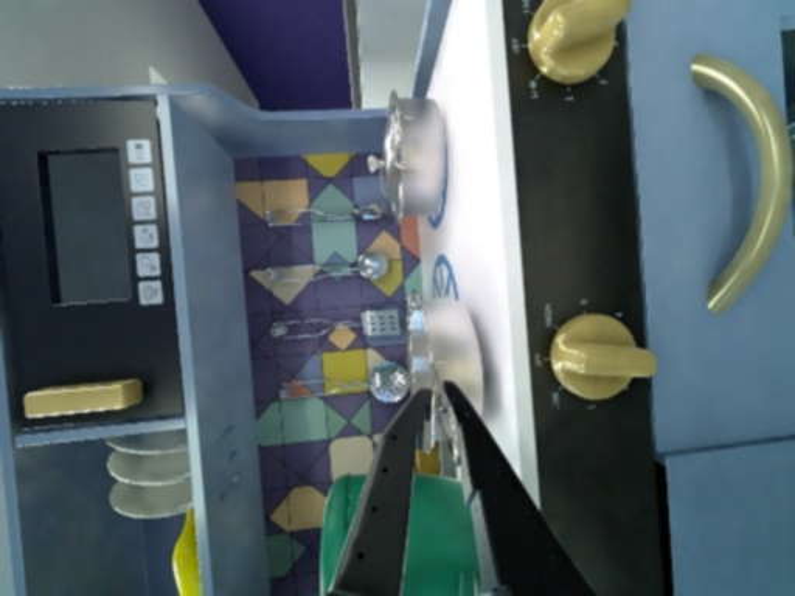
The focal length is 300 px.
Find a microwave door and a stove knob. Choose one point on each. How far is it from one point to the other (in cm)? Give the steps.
Microwave door: pixel (76, 210), depth ≈ 24.1 cm
Stove knob: pixel (603, 343), depth ≈ 13.3 cm
Difference in the image plane ≈ 36.1 cm
Depth difference = 24.1 − 13.3 = 10.8 cm
Distance = √(difference in the image plane² + depth difference²) = √(36.1² + 10.8²) = 37.7 cm
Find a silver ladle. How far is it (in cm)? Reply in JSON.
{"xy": [368, 264], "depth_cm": 34.0}
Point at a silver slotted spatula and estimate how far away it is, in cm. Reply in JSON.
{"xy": [378, 322], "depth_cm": 34.1}
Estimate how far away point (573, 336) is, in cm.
13.2
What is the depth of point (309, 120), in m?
0.28
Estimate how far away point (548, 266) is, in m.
0.14
